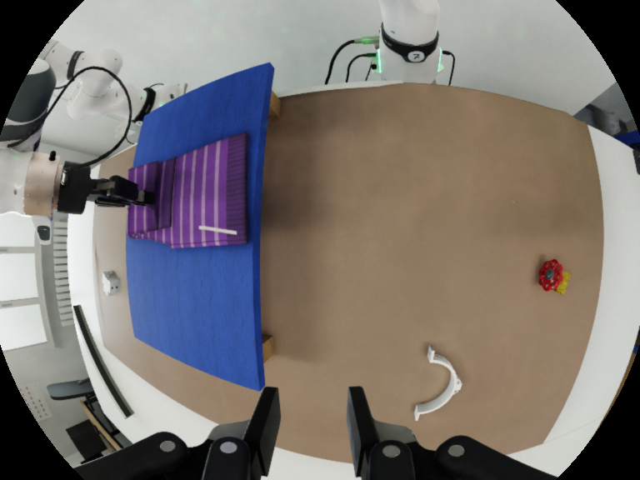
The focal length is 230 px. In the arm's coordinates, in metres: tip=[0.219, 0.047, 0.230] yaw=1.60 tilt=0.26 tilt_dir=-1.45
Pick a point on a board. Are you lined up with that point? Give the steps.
Board: at (198, 282)
Going straight down, the gripper lands at: (364, 288)
Error right in the picture ≈ -0.244 m
Error up in the picture ≈ 0.009 m
Picture right, in the arm's axes = (cos(yaw), sin(yaw)) = (cos(1.60), sin(1.60)) = (-0.029, 1.000)
Picture up, in the arm's axes = (-sin(yaw), cos(yaw)) = (-1.000, -0.029)
Move = error right × picture right + error up × picture up = -0.244 × (-0.029, 1.000) + 0.009 × (-1.000, -0.029) = (-0.002, -0.244) m
Goal = tip + move = (0.219, 0.047) + (-0.002, -0.244) = (0.217, -0.197) m
Length of the move = √((-0.002)² + (-0.244)²) = 0.244 m
Lined up (within 0.02 m)? 0.244 ≥ 0.02, so no
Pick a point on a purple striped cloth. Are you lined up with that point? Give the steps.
Purple striped cloth: at (209, 172)
Going straight down, the gripper lands at: (364, 288)
Error right in the picture ≈ -0.216 m
Error up in the picture ≈ 0.178 m
Picture right, in the arm's axes = (cos(yaw), sin(yaw)) = (cos(1.60), sin(1.60)) = (-0.029, 1.000)
Picture up, in the arm's axes = (-sin(yaw), cos(yaw)) = (-1.000, -0.029)
Move = error right × picture right + error up × picture up = -0.216 × (-0.029, 1.000) + 0.178 × (-1.000, -0.029) = (-0.172, -0.221) m
Goal = tip + move = (0.219, 0.047) + (-0.172, -0.221) = (0.047, -0.174) m
Length of the move = √((-0.172)² + (-0.221)²) = 0.280 m
Lined up (within 0.02 m)? 0.280 ≥ 0.02, so no
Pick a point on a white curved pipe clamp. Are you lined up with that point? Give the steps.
White curved pipe clamp: at (444, 397)
Going straight down, the gripper lands at: (364, 288)
Error right in the picture ≈ 0.159 m
Error up in the picture ≈ -0.202 m
Picture right, in the arm's axes = (cos(yaw), sin(yaw)) = (cos(1.60), sin(1.60)) = (-0.029, 1.000)
Picture up, in the arm's axes = (-sin(yaw), cos(yaw)) = (-1.000, -0.029)
Move = error right × picture right + error up × picture up = 0.159 × (-0.029, 1.000) + (-0.202) × (-1.000, -0.029) = (0.197, 0.165) m
Goal = tip + move = (0.219, 0.047) + (0.197, 0.165) = (0.416, 0.212) m
Length of the move = √(0.197² + 0.165²) = 0.257 m
Lined up (within 0.02 m)? 0.257 ≥ 0.02, so no
